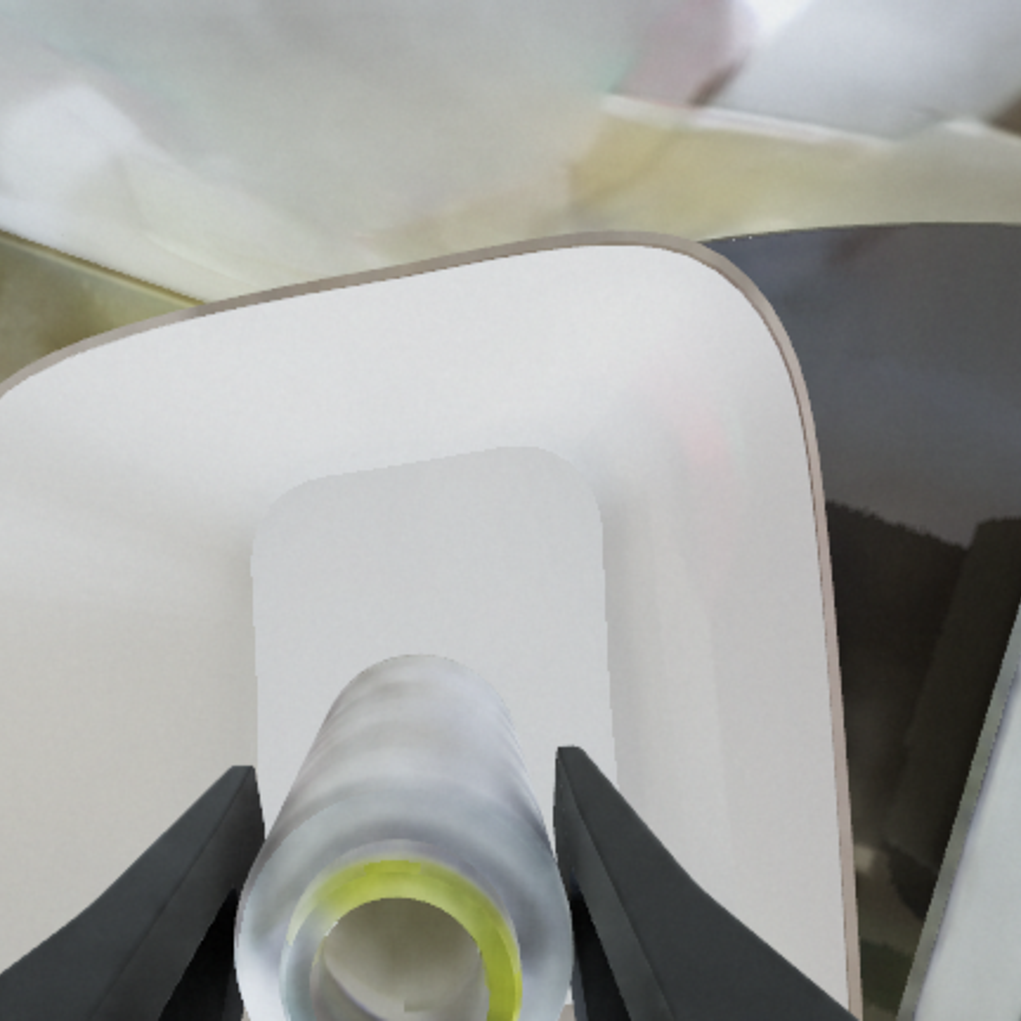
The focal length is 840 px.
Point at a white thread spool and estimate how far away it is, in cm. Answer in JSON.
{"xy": [395, 873], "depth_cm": 8.7}
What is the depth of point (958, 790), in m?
0.26
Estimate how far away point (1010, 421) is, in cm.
26.2
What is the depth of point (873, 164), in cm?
30.5
